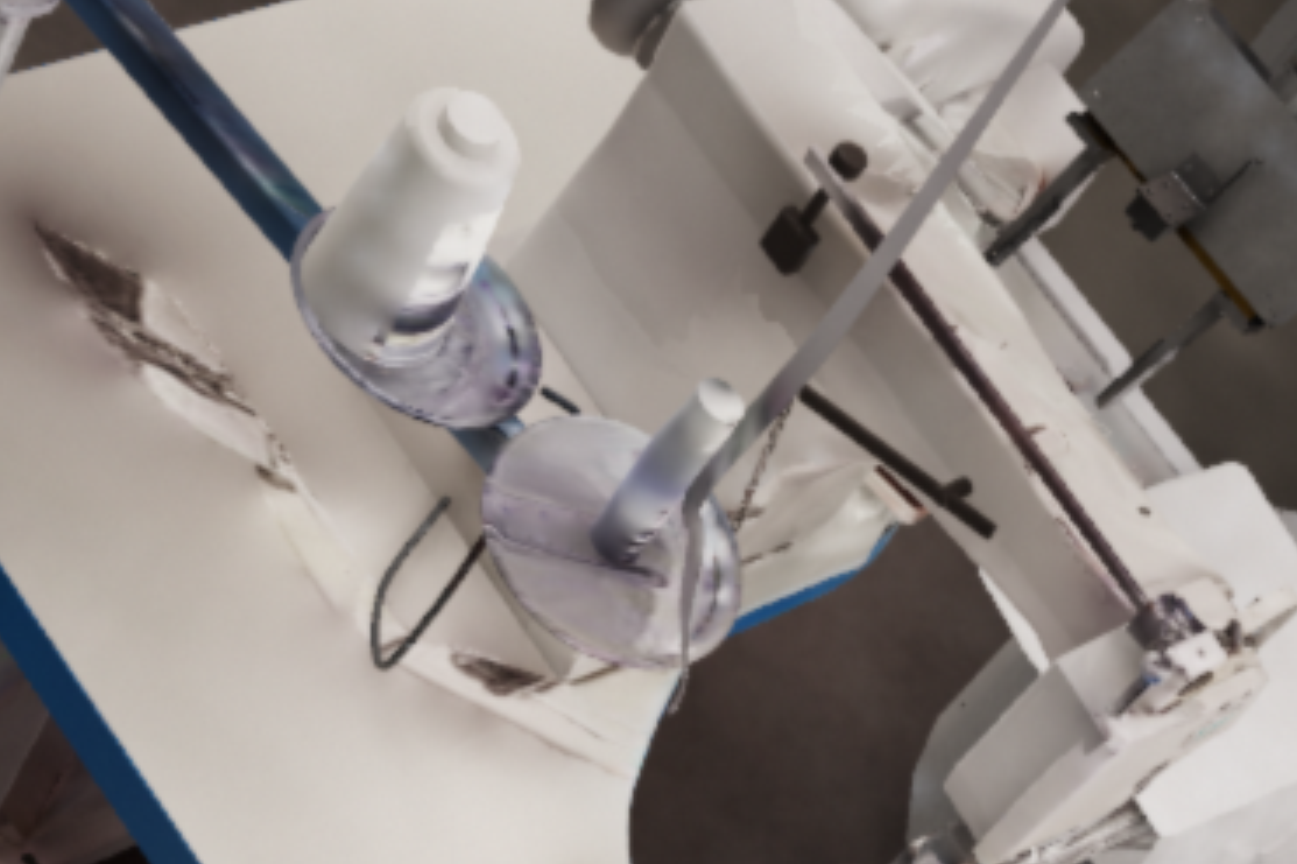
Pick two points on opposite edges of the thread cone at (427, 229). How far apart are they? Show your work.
Physical span: about 6.1 cm
Endpoints: (346, 189), (482, 256)
Span in pixels = sqrt((482 - 346)^2 + (256 - 189)^2) = 152 px
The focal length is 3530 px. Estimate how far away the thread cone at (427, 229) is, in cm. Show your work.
Depth = focal length * physical span / span in pixels = 3530 * 6.1 / 152 = 141.7 cm
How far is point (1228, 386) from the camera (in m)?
3.351
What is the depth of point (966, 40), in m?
2.005
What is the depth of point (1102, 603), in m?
1.704
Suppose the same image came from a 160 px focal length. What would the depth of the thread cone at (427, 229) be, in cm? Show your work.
Depth = focal length * physical span / span in pixels = 160 * 6.1 / 152 = 6.4 cm
